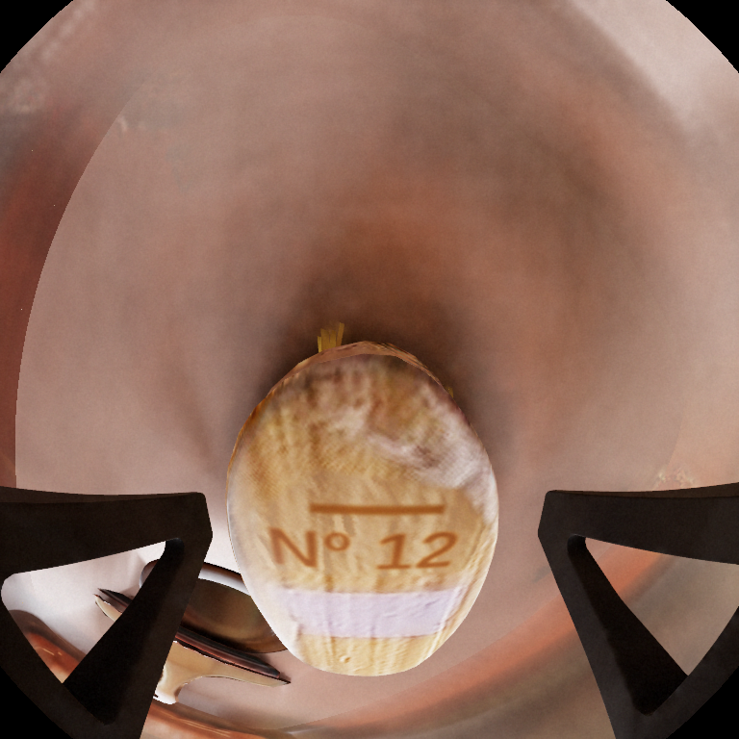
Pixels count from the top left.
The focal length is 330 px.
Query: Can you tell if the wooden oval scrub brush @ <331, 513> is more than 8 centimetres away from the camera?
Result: No.
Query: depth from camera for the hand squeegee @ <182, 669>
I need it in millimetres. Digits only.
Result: 110
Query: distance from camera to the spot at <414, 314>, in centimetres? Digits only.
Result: 7.1
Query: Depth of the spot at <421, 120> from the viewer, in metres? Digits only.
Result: 0.057
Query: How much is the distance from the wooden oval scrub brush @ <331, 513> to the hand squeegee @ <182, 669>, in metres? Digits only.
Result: 0.190
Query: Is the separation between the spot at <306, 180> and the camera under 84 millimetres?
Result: Yes.
